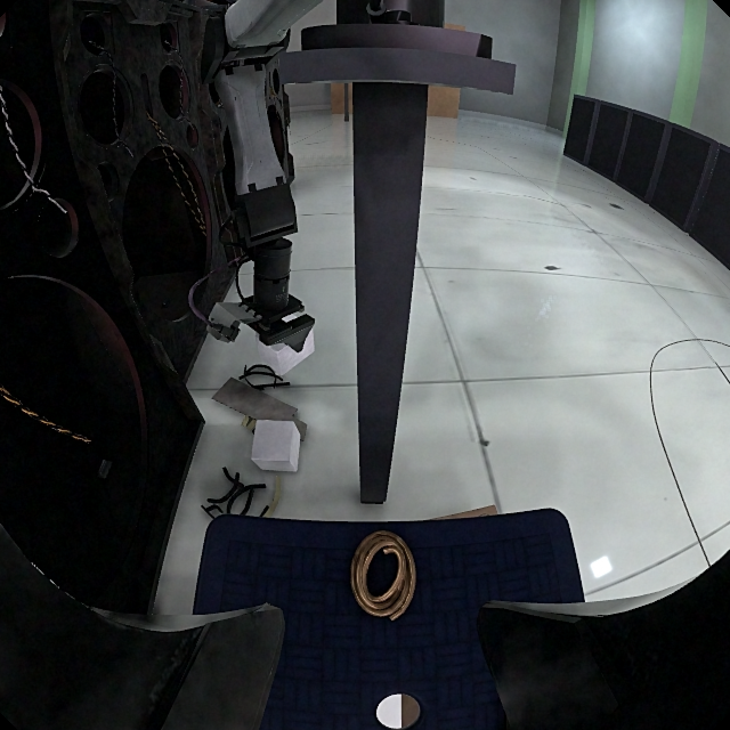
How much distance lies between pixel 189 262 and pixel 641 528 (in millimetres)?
1403

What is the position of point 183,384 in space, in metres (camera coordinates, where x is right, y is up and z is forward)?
(-0.323, -0.035, 0.559)

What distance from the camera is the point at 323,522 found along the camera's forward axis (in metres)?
0.202

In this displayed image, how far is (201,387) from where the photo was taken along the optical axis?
732 mm

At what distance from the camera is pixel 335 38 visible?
8.0 centimetres

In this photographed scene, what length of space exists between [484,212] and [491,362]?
1029 millimetres

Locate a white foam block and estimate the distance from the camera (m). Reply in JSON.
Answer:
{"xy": [275, 447], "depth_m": 0.553}

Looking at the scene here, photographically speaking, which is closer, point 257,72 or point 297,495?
point 257,72

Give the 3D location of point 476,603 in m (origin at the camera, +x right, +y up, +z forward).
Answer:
(0.065, -0.140, 0.163)

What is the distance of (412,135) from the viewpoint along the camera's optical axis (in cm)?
16.9

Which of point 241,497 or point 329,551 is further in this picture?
point 241,497

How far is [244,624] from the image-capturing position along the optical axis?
0.197 ft

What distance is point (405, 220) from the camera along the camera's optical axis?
0.210 m

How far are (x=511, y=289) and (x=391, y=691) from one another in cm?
107.6

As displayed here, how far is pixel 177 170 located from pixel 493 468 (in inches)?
42.67

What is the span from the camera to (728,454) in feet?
1.812

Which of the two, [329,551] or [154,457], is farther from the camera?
[154,457]

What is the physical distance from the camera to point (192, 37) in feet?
1.670
